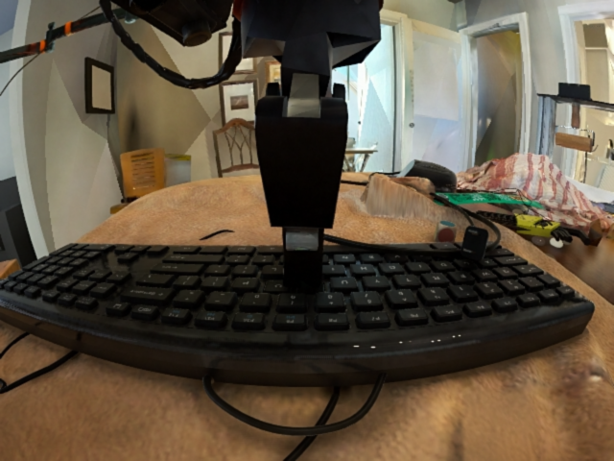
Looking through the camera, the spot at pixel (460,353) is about 102 mm away.
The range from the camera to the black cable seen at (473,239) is 166 mm.
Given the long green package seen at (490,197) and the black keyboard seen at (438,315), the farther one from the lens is the long green package.
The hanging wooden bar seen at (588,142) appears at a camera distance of 417 mm.
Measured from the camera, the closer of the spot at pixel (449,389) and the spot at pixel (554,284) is the spot at pixel (449,389).
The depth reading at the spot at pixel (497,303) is 117 mm.
